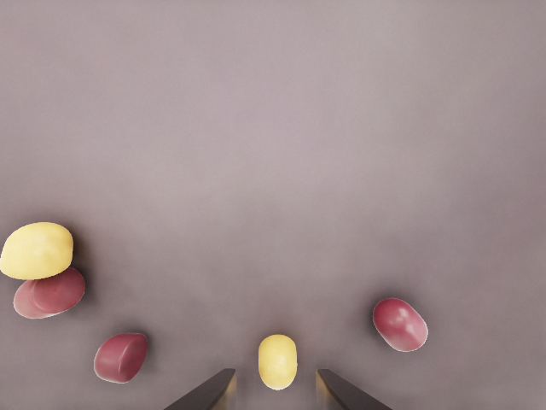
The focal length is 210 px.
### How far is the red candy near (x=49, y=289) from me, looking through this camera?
About 5.7cm

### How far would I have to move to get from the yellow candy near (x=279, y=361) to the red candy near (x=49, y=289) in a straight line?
About 6.8cm

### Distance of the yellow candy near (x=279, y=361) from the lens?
About 6.4cm

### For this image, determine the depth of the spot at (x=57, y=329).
About 7.2cm

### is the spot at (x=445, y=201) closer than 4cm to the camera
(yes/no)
No

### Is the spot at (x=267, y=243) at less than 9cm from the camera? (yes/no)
Yes

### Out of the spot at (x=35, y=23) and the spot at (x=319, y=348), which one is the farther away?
The spot at (x=319, y=348)

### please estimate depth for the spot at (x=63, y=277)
About 6.1cm

